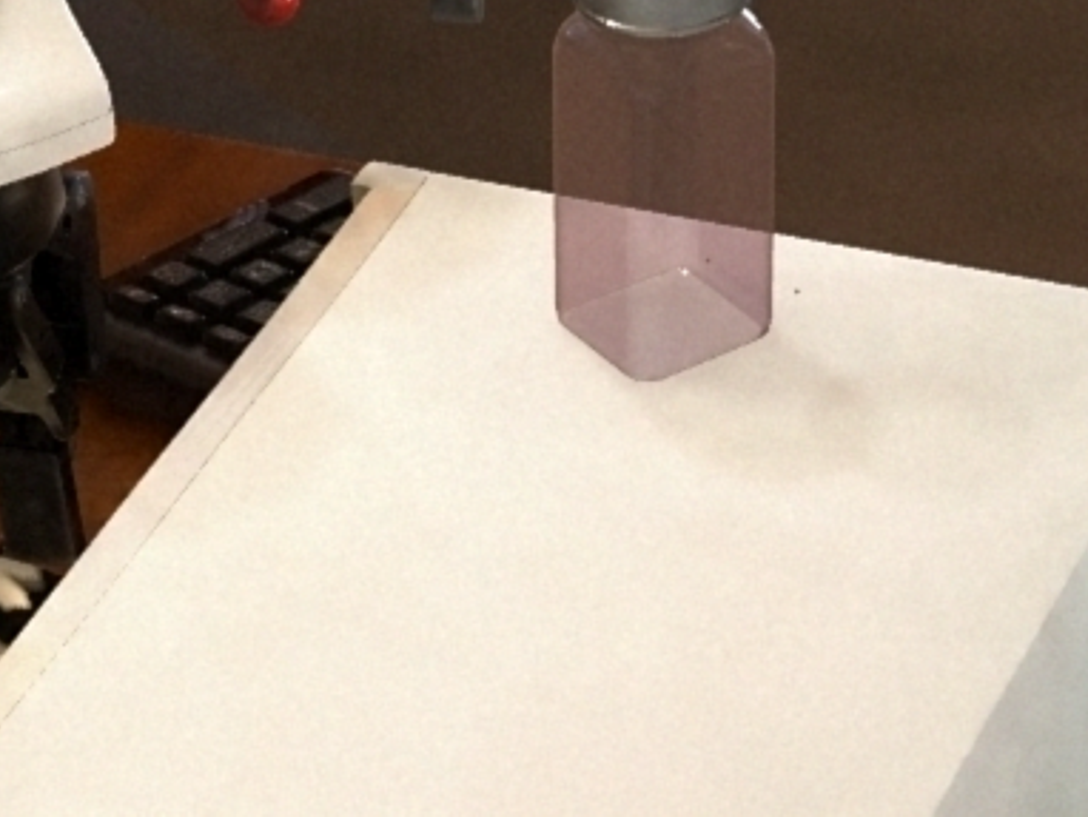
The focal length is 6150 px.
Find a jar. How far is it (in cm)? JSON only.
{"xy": [639, 294], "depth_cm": 146.3}
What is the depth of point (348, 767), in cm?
135.7
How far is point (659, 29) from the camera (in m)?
1.432
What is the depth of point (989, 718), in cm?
135.5
